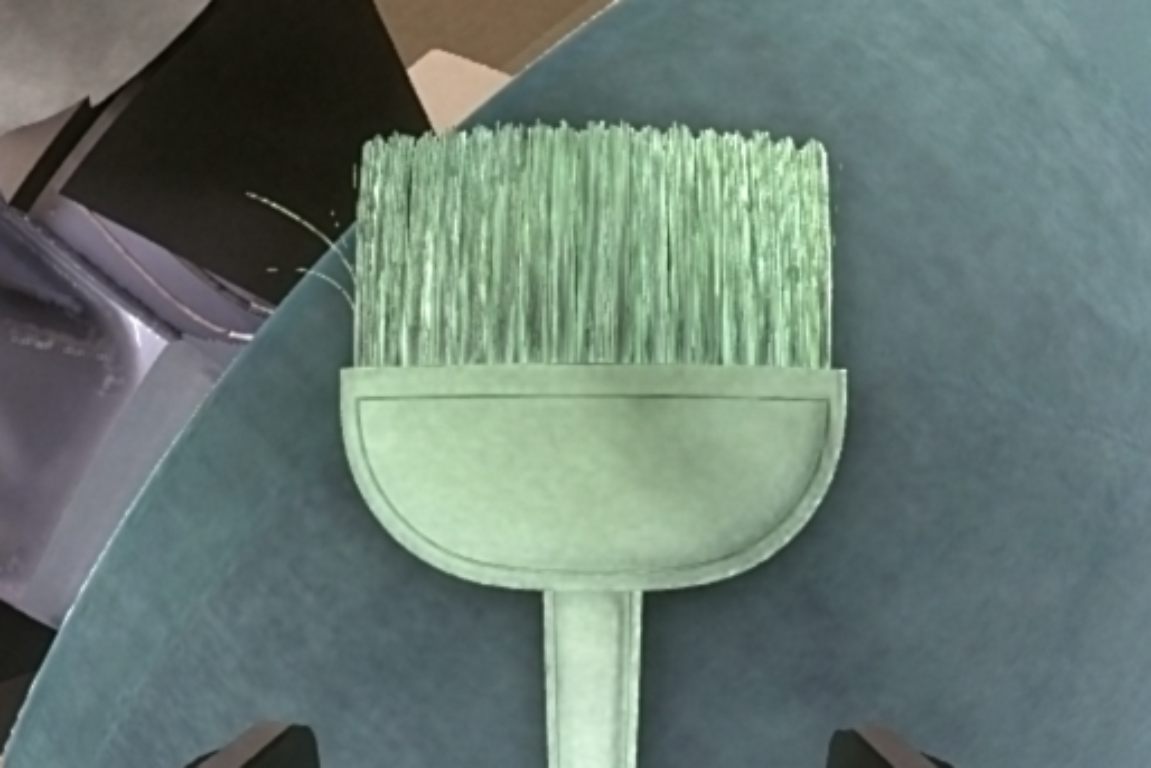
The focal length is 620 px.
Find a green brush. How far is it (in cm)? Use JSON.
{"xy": [708, 451], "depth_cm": 13.6}
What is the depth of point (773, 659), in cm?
14.4
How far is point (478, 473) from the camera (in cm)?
13.6
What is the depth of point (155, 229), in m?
0.205
